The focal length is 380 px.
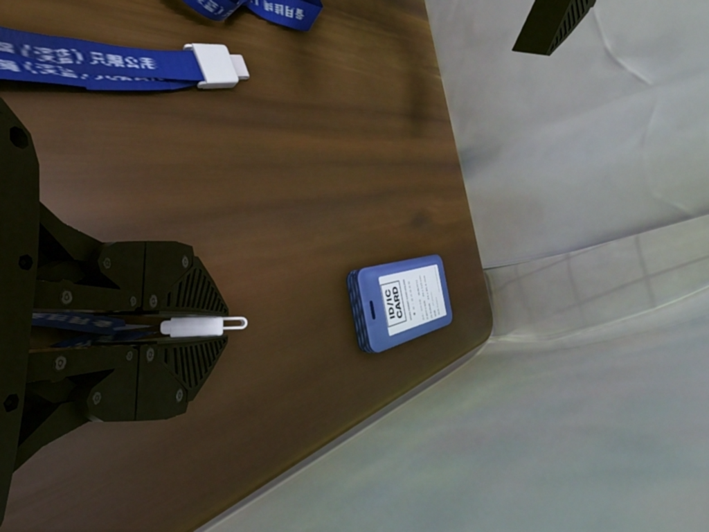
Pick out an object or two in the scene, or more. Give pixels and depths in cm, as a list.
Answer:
- white clip (194,325): 18.7 cm
- blue lanyard (58,68): 19.7 cm
- blue badge holder (418,282): 34.6 cm

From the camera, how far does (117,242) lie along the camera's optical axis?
11.7 centimetres

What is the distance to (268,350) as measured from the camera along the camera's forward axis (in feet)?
0.85

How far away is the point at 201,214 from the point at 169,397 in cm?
13.0

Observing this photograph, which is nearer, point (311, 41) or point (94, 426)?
point (94, 426)

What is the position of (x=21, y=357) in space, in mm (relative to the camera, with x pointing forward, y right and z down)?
(68, -59, 16)

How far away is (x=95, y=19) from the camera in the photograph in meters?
0.22

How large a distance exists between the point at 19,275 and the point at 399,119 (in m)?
0.36

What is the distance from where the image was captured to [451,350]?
389 millimetres

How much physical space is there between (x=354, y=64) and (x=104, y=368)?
329mm

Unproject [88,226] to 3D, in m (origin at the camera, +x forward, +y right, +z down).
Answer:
(0.201, -0.139, -0.020)

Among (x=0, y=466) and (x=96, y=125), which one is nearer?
(x=0, y=466)

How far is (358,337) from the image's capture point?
309mm

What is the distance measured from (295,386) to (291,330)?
0.130 ft

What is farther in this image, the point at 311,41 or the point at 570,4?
the point at 311,41

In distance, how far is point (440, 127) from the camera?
42.7 centimetres

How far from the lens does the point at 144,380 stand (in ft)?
0.42

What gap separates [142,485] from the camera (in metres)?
0.20
